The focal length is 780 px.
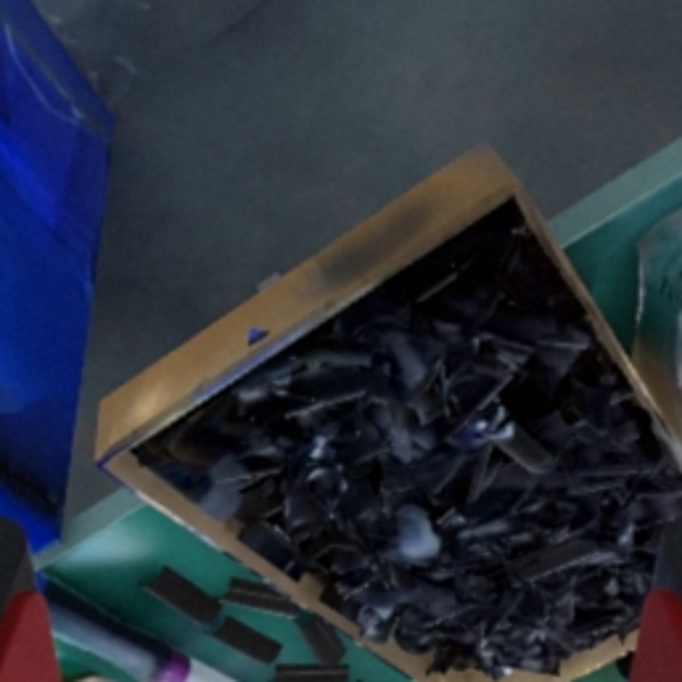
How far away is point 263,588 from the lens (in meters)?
0.547

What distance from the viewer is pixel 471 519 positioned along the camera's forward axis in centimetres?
47.6

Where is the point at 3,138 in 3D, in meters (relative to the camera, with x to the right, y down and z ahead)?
(-0.308, -0.184, 0.711)

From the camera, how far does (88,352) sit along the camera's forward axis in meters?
1.313

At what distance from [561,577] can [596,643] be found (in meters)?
0.093

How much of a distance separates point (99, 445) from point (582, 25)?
1018mm

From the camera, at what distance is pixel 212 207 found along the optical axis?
3.938ft

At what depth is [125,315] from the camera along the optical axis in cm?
128.4

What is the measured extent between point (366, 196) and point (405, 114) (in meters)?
0.141

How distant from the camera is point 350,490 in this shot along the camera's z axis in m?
0.432

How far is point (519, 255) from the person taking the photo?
0.376 meters

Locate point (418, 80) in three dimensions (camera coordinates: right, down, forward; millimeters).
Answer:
(112, -379, 1144)

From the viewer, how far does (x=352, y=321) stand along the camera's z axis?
1.262 ft

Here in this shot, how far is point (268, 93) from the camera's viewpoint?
1.114 meters

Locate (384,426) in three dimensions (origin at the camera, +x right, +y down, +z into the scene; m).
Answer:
(0.023, 0.047, 0.425)
